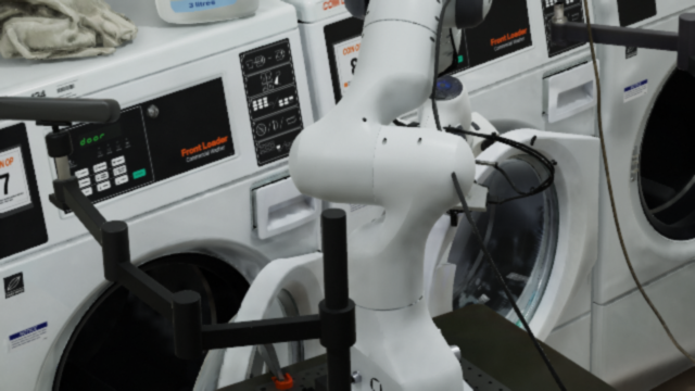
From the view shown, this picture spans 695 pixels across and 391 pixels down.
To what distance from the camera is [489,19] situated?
12.287ft

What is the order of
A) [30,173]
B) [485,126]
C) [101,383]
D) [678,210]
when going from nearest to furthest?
[30,173]
[485,126]
[101,383]
[678,210]

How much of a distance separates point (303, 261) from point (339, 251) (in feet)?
3.22

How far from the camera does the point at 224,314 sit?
12.016ft

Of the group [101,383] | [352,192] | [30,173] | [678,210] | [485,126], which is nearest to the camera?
[352,192]

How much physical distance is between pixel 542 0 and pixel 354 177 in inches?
44.92

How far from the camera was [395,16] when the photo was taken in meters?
2.86

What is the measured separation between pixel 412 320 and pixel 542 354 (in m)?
0.21

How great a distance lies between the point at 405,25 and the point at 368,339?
1.429 ft

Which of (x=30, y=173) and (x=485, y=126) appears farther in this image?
(x=485, y=126)

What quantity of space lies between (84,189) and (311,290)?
0.45 metres

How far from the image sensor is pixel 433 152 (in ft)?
9.10

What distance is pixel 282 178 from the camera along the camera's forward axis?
11.492ft

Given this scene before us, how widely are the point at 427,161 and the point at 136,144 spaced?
67.7 cm

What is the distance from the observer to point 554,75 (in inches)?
152.04

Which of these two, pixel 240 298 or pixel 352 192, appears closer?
pixel 352 192

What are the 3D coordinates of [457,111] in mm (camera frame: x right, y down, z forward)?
(176, -134, 3324)

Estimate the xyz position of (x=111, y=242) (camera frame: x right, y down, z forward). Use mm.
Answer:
(-289, 58, 2551)

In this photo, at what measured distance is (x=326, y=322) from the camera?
246.7 centimetres

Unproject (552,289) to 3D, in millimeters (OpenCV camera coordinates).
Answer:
(392, 180, 3990)

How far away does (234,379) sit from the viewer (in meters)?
3.12

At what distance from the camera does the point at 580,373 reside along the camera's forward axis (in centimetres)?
308.1

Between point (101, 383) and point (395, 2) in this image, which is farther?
point (101, 383)
